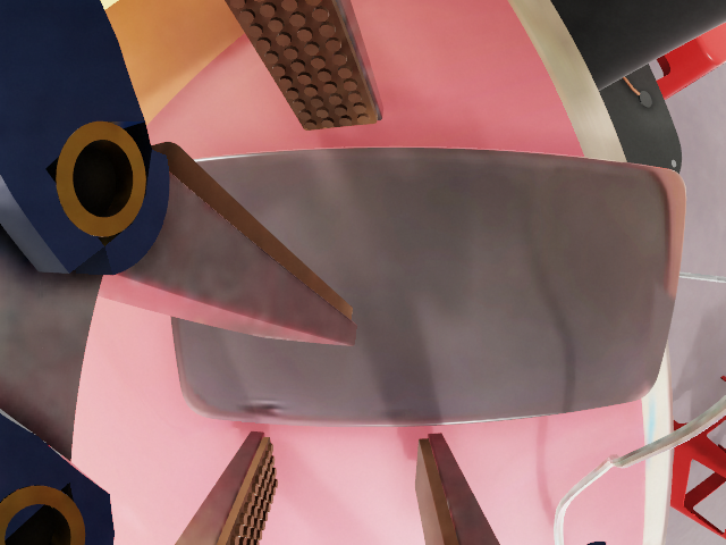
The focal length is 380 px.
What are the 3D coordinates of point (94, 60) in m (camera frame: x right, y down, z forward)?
(-0.014, -0.011, 0.014)

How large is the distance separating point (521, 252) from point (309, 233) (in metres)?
0.058

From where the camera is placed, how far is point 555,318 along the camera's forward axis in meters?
0.100

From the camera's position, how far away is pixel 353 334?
0.235ft

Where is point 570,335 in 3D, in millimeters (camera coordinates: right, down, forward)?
(62, 19, 101)

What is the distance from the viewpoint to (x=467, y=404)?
0.336 ft

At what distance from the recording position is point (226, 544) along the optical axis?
2.41 inches

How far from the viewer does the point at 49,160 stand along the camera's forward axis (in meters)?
0.012

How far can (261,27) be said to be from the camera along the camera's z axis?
0.063 m

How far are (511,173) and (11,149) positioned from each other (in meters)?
0.104

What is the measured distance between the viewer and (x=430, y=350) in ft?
0.331

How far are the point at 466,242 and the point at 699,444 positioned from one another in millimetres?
1268

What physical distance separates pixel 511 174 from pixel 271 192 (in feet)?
0.214

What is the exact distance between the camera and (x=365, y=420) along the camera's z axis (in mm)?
103

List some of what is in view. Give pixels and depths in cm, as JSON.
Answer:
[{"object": "white cable", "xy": [652, 450], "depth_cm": 5.8}]
